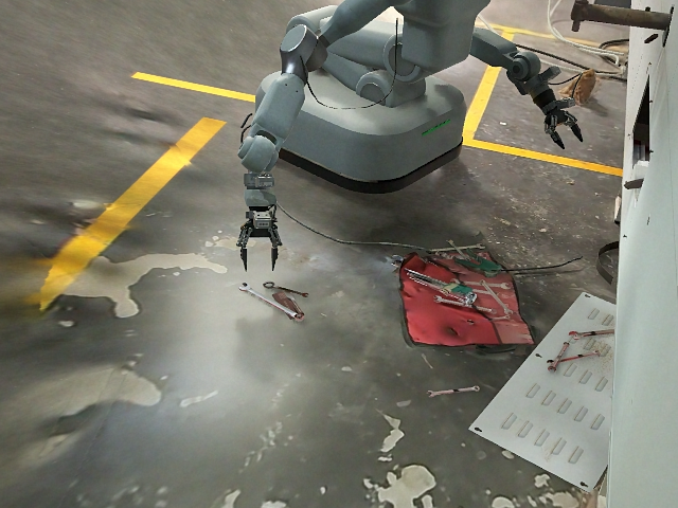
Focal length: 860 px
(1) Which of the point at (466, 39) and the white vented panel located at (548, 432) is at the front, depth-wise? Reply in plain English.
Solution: the white vented panel located at (548, 432)
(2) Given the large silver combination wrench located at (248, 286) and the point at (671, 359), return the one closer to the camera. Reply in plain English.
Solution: The point at (671, 359) is in front.
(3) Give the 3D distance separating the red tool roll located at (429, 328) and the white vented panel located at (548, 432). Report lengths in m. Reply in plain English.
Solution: About 0.4 meters.
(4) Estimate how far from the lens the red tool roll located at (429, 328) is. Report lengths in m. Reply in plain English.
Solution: Close to 2.2 meters.
